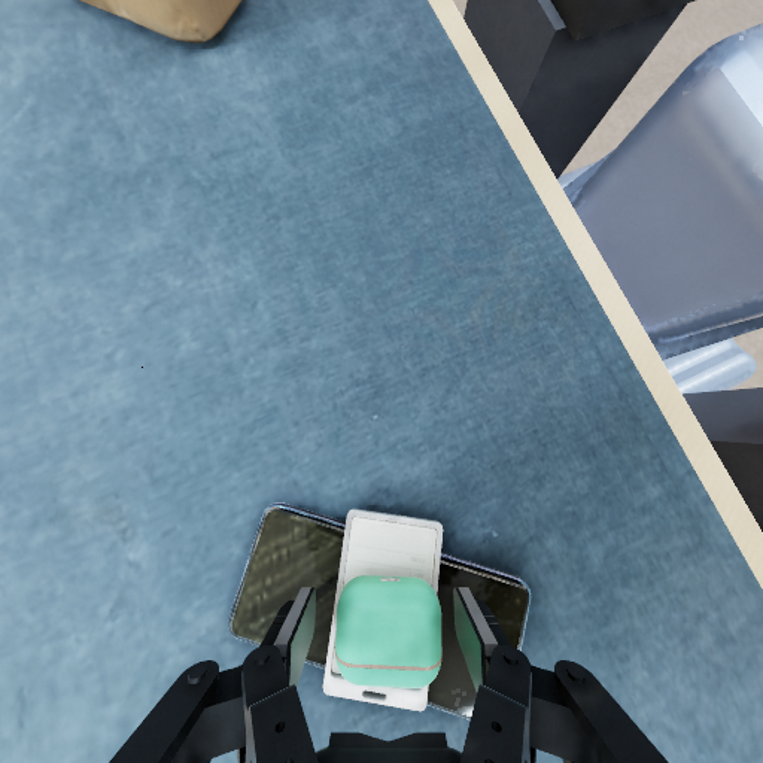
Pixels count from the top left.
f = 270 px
The gripper should point straight at pixel (634, 385). How far must it move in each in-plane direction, in centimeters? Use signs: + is right and up.
Answer:
(+16.7, +11.6)
On which side, left or right, of the fingers is pixel (216, 27)?
Answer:
left
Is pixel (634, 623) within a radius of 24 centimetres around the gripper fingertips? Yes or no?
Answer:
yes
